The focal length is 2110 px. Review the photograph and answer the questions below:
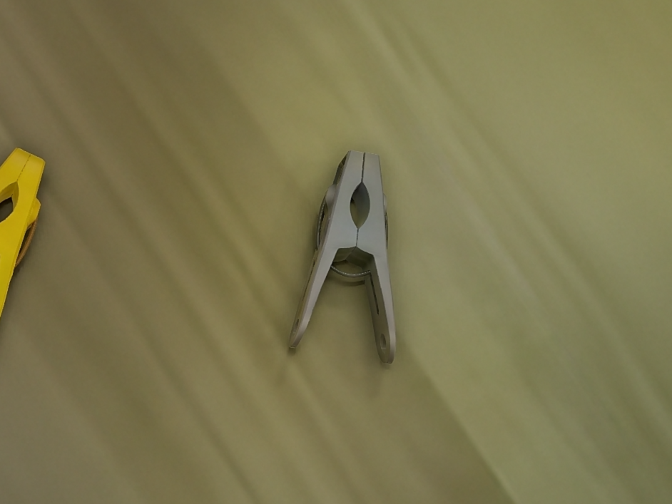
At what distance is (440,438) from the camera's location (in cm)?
54.6

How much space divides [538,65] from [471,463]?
0.385 ft

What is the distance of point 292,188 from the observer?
0.558 metres

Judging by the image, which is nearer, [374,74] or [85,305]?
[85,305]

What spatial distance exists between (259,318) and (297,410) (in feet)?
0.086

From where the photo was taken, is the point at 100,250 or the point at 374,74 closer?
the point at 100,250

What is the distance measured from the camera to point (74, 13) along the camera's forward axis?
558mm

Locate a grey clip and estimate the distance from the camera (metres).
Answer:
(369, 240), 0.545 metres

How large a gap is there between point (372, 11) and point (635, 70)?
3.06 inches

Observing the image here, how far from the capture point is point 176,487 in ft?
1.720

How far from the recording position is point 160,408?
1.737ft

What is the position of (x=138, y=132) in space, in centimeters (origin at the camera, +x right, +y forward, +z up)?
(-5.2, 55.2, 3.1)

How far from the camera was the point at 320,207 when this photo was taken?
0.551 metres

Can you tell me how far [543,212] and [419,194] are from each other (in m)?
0.035

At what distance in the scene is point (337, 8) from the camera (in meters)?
0.579

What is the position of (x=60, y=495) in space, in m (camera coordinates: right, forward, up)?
(-0.067, 0.516, -0.060)

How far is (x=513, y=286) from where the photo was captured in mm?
566

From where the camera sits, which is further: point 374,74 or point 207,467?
point 374,74
